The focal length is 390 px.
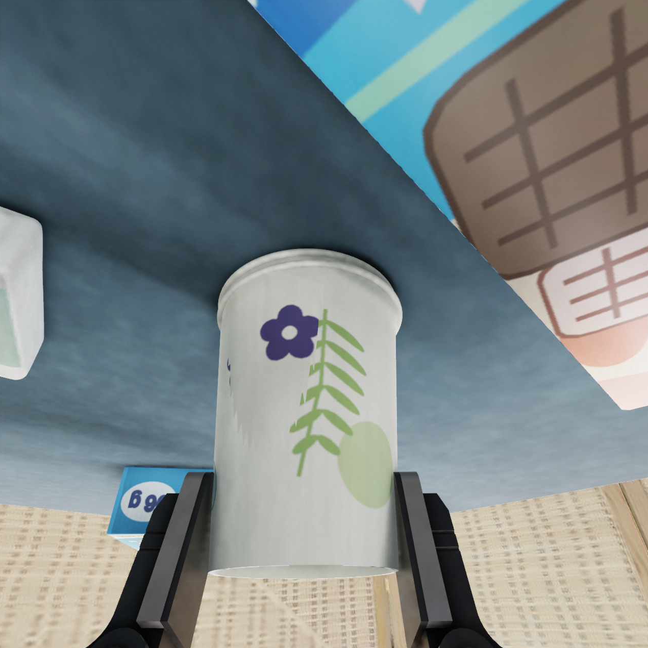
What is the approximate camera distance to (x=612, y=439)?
0.290 metres

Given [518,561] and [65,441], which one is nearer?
[65,441]

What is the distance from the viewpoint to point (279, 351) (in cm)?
11.5

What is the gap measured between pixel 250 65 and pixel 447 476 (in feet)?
1.207

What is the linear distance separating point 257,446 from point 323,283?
54 mm

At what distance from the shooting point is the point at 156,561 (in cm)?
9.1

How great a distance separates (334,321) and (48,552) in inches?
31.71

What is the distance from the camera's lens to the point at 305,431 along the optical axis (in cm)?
10.2

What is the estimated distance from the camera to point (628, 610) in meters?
0.584

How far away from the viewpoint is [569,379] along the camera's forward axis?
21.2cm

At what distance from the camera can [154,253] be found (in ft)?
0.438

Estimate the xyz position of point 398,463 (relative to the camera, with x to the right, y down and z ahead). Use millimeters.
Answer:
(63, 118, 331)

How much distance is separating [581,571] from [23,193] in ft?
2.807

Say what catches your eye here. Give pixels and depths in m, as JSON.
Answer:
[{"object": "white paper cup", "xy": [263, 337], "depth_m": 0.119}]

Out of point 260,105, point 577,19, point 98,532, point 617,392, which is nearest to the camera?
point 577,19

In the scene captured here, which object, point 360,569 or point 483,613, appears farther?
point 483,613

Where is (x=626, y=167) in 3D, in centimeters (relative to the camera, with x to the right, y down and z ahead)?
(4.4, -2.3, 5.6)

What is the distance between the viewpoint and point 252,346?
0.393 feet
